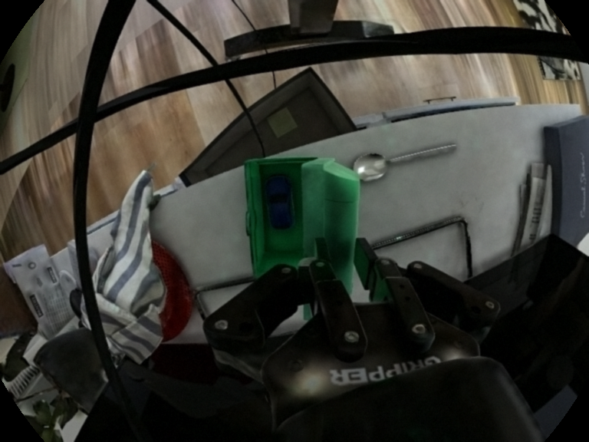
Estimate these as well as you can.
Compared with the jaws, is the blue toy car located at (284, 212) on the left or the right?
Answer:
Should be left.
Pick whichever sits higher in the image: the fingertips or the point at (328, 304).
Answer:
In the image, the fingertips appear higher than the point at (328, 304).
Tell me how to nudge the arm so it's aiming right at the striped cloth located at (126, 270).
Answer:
29 cm left and 9 cm down in the end effector's frame.
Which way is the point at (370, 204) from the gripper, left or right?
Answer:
Right, judging by the image.
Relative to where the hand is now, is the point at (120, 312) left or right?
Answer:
It's left for the point at (120, 312).
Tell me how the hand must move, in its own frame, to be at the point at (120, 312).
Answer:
The hand-frame displacement from the fingertips to the point at (120, 312) is 29 cm left, 13 cm down and 3 cm forward.
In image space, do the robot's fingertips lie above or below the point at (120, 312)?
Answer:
In the image, the robot's fingertips are above the point at (120, 312).
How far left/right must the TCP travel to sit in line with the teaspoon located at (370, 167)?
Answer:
Something like 6 cm right.
